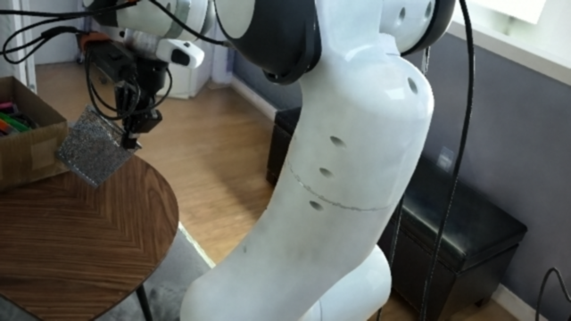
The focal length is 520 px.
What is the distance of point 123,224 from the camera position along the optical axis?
90.5 centimetres

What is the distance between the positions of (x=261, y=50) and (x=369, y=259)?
30.3 centimetres

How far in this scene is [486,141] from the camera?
222.2 centimetres

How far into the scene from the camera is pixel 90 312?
0.733 meters

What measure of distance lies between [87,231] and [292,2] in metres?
0.651

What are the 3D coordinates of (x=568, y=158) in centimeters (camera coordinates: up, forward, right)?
(0.8, 195.2, 106.2)

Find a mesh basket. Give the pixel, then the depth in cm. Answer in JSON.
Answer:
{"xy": [67, 160], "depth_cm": 95.2}

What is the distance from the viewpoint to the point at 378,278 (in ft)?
1.931

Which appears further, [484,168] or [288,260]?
[484,168]

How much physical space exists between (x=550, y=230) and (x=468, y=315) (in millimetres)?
492

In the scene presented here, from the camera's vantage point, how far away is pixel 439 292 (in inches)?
77.79

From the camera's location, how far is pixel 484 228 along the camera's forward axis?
201.2cm

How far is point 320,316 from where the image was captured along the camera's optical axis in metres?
0.539

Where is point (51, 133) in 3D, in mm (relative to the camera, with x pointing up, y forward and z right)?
(49, 937, -421)

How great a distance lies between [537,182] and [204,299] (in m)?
1.903

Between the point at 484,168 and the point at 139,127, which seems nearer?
the point at 139,127

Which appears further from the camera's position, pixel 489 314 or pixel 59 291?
pixel 489 314

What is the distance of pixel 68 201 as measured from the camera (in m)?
0.928
